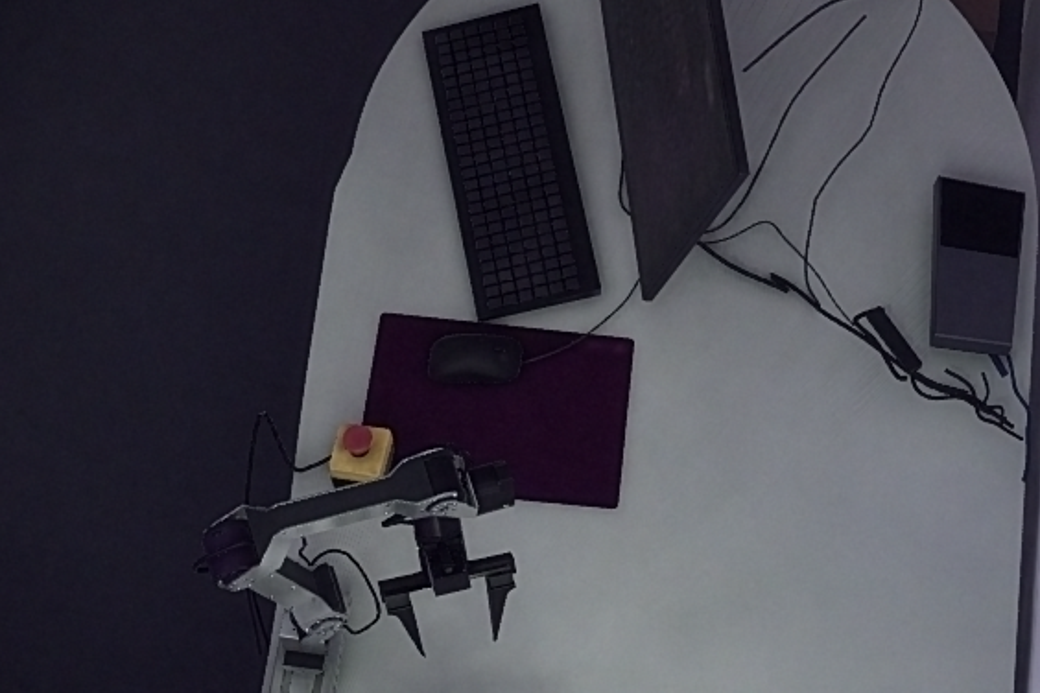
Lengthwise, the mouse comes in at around 0.12 m.
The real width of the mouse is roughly 0.06 m.
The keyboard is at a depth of 4.07 m.
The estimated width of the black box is 0.12 m.
